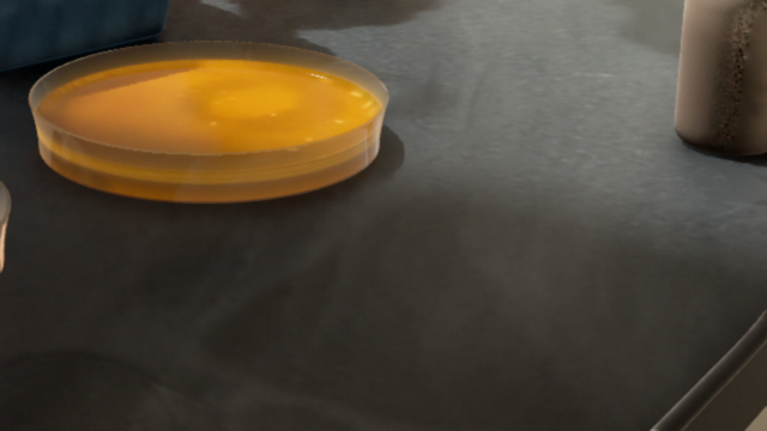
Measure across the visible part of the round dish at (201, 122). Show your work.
Physical size ≈ 10.4 cm
Opposite edges: (35, 122), (382, 122)
Apparent size = 382 − 35 = 347 px
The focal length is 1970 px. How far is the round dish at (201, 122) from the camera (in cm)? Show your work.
Depth = focal length × physical size / apparent size = 1970 × 10.4 / 347 = 59.0 cm
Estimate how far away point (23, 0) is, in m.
0.68
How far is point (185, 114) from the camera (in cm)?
62.6
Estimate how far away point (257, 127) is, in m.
0.62
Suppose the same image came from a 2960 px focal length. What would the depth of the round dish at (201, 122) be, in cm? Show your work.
Depth = focal length × physical size / apparent size = 2960 × 10.4 / 347 = 88.7 cm
